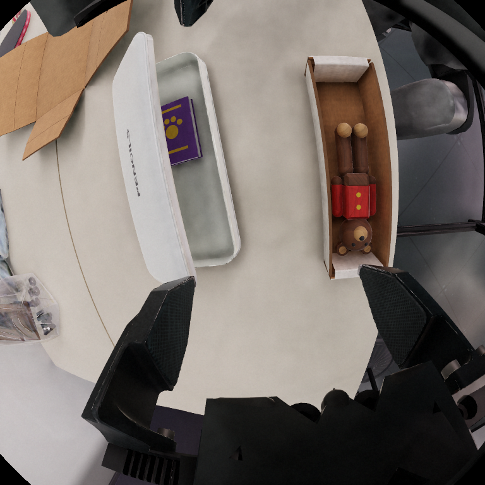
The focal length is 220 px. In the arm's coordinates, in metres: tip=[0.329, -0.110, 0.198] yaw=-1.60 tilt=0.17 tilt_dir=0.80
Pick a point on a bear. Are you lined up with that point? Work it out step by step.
Bear: pixel (354, 193)
Going straight down, the gripper lands at: (280, 224)
Error right in the image ≈ 0.061 m
Error up in the image ≈ 0.030 m
Image right, in the arm's axes = (cos(yaw), sin(yaw)) = (cos(-1.60), sin(-1.60)) = (-0.029, -1.000)
Image up, in the arm's axes = (-sin(yaw), cos(yaw)) = (1.000, -0.029)
Move = error right × image right + error up × image up = 0.061 × (-0.029, -1.000) + 0.030 × (1.000, -0.029) = (0.028, -0.062) m
Goal = tip + move = (0.329, -0.110) + (0.028, -0.062) = (0.357, -0.172) m
Distance to move = √(0.028² + (-0.062)²) = 0.068 m
Lined up (within 0.02 m)? 0.068 ≥ 0.02, so no
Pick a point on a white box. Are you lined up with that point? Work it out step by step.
White box: pixel (174, 203)
Going straight down, the gripper lands at: (280, 224)
Error right in the image ≈ -0.061 m
Error up in the image ≈ 0.034 m
Image right, in the arm's axes = (cos(yaw), sin(yaw)) = (cos(-1.60), sin(-1.60)) = (-0.029, -1.000)
Image up, in the arm's axes = (-sin(yaw), cos(yaw)) = (1.000, -0.029)
Move = error right × image right + error up × image up = -0.061 × (-0.029, -1.000) + 0.034 × (1.000, -0.029) = (0.036, 0.060) m
Goal = tip + move = (0.329, -0.110) + (0.036, 0.060) = (0.365, -0.050) m
Distance to move = √(0.036² + 0.060²) = 0.070 m
Lined up (within 0.02 m)? 0.070 ≥ 0.02, so no
